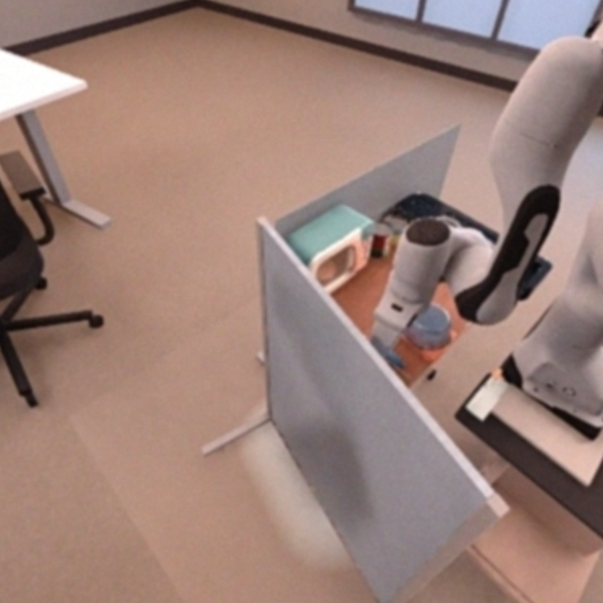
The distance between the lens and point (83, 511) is 1.4 meters.
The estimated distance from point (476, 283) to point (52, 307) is 1.9 meters.
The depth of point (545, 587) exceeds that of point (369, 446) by 0.3 meters.
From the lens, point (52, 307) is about 2.0 meters away.
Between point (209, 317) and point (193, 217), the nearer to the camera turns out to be point (209, 317).
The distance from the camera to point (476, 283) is 0.7 meters.
